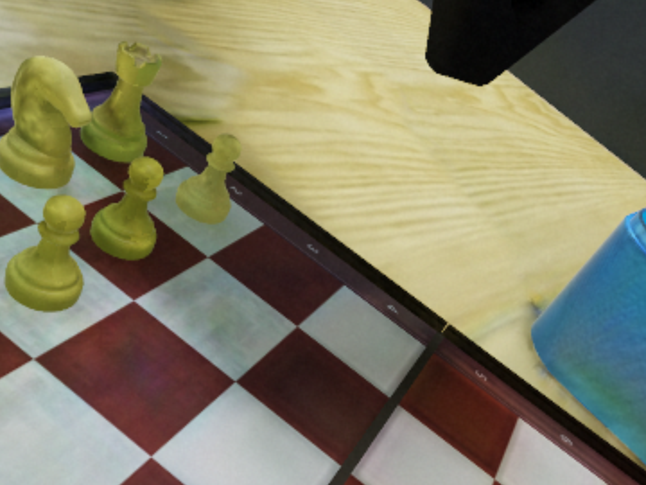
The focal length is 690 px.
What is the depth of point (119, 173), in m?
0.161
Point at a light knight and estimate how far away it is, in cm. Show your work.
Location: (42, 115)
Edges: (31, 186), (60, 62)
Apparent span = √((60 - 31)² + (186 - 62)²) = 127 px
Physical span ≈ 2.6 cm
Distance from the camera = focal length · physical span / apparent span = 690 · 2.6 / 127 = 14.1 cm
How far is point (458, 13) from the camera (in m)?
0.113
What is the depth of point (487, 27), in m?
0.117
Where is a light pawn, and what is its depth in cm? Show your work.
Location: (209, 203)
Edges: (193, 218), (234, 136)
Apparent span = √((234 - 193)² + (218 - 136)²) = 92 px
Physical span ≈ 2.1 cm
Distance from the camera = focal length · physical span / apparent span = 690 · 2.1 / 92 = 15.8 cm
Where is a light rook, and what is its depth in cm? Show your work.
Location: (137, 69)
Edges: (105, 157), (150, 55)
Apparent span = √((150 - 105)² + (157 - 55)²) = 111 px
Physical span ≈ 2.6 cm
Distance from the camera = focal length · physical span / apparent span = 690 · 2.6 / 111 = 16.2 cm
